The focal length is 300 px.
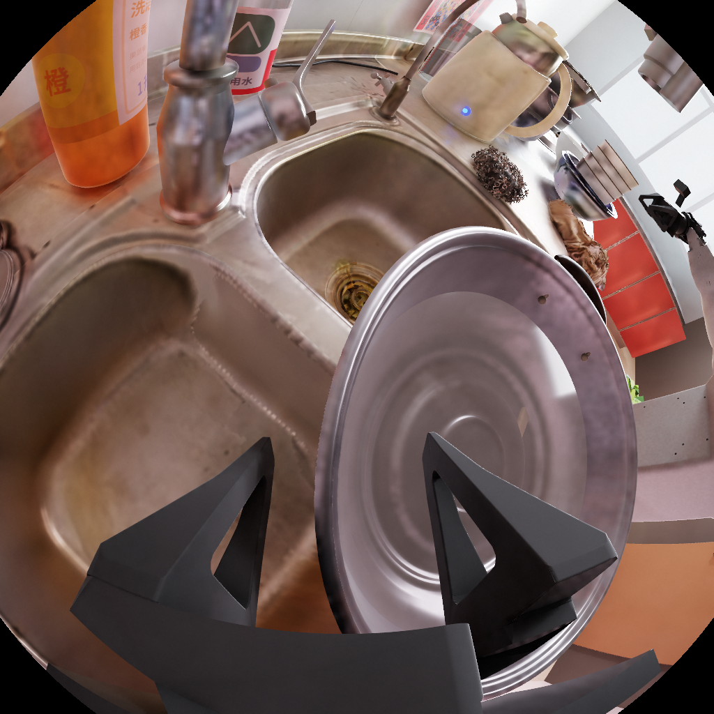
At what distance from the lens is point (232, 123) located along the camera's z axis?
0.13 m

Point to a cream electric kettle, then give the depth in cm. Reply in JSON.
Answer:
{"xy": [485, 108], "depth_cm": 33.4}

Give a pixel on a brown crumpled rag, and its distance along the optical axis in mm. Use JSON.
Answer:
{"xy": [572, 239], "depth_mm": 396}

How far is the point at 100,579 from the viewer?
30mm

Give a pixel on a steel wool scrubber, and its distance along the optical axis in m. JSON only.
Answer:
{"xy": [489, 162], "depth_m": 0.318}

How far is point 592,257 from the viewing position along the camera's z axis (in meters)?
0.37

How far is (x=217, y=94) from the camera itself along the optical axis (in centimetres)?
10.2

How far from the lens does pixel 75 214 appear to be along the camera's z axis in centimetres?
13.8

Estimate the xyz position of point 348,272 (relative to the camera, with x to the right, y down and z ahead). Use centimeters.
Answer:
(-1.2, -11.9, 41.5)

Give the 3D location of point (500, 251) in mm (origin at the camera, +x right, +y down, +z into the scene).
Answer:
(88, -64, 164)

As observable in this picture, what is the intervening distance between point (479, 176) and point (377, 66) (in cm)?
32.1

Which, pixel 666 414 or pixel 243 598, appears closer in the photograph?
pixel 243 598

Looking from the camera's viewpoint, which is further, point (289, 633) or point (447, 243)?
point (447, 243)

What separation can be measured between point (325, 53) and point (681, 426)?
0.83 m

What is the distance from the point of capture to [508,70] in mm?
261

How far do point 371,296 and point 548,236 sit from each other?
1.428 feet

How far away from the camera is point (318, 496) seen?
0.257 ft

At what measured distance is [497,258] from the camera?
16.9 cm

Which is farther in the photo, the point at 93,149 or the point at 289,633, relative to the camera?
the point at 93,149

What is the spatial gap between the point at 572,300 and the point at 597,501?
0.572 ft

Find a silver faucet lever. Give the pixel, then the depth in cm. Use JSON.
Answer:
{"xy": [293, 116], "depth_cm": 13.2}
